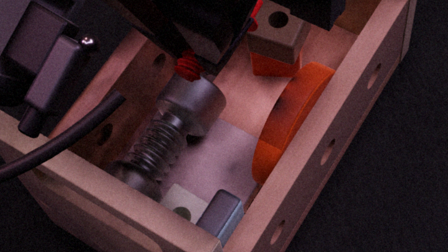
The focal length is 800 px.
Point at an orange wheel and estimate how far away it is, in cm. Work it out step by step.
Pixel: (270, 144)
Opposite edges: (251, 171), (320, 63)
Size in the image = √((320 − 251)² + (171 − 63)²) = 128 px
Real size ≈ 6.6 cm
Depth = focal length × real size / size in the image = 800 × 6.6 / 128 = 41.2 cm
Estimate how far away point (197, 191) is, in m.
0.447
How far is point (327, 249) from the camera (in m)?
0.445
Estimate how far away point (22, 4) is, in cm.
20.8
